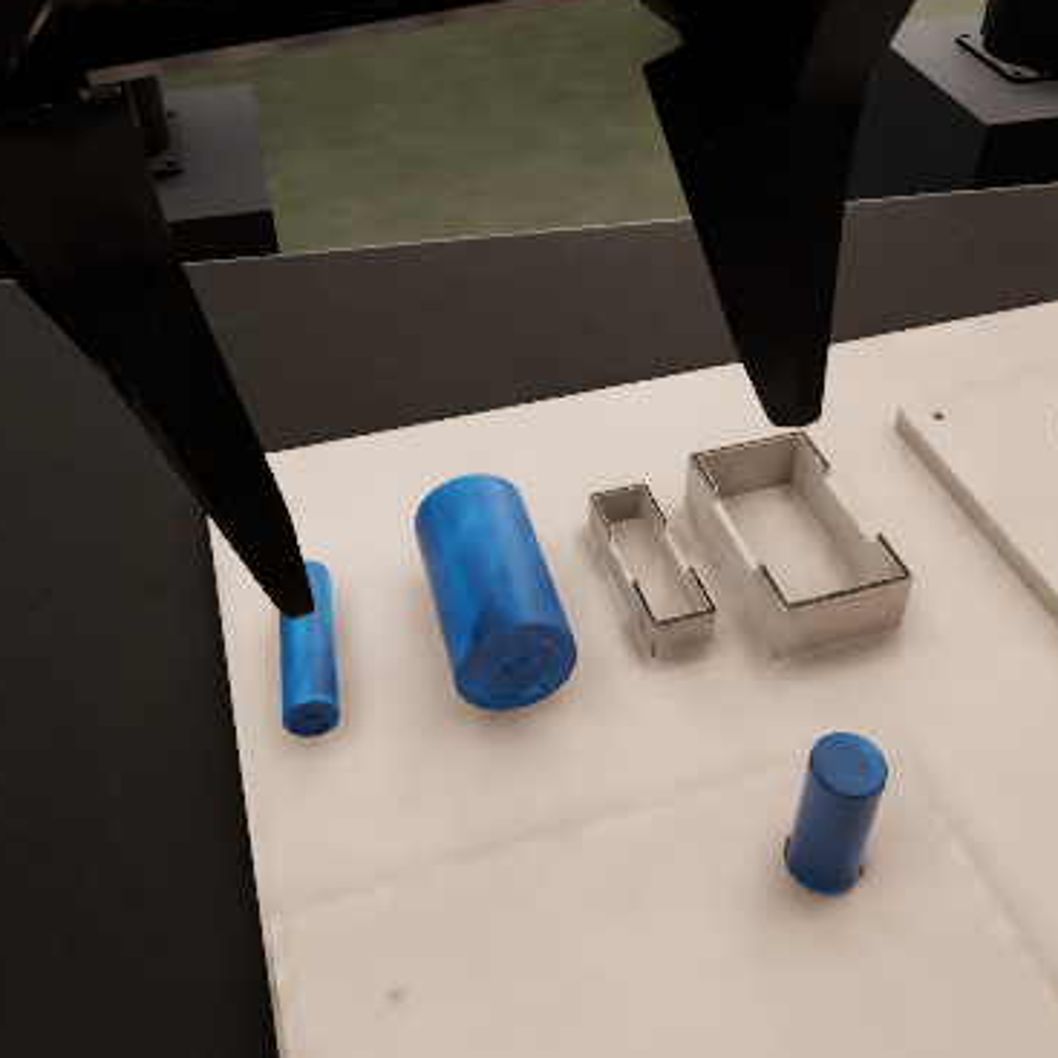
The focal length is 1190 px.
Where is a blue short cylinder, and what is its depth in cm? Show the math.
Pixel: (820, 825)
Opposite edges: (798, 802), (873, 824)
Size in pixels = √((873 - 798)² + (824 - 802)²) = 78 px
Real size ≈ 1.6 cm
Distance = focal length × real size / size in pixels = 1190 × 1.6 / 78 = 24.4 cm
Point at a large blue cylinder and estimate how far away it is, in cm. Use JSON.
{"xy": [511, 621], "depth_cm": 29.3}
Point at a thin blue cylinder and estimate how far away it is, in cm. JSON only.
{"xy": [304, 699], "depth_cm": 29.6}
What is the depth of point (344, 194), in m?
2.069
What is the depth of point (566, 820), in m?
0.287
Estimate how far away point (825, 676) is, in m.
0.322
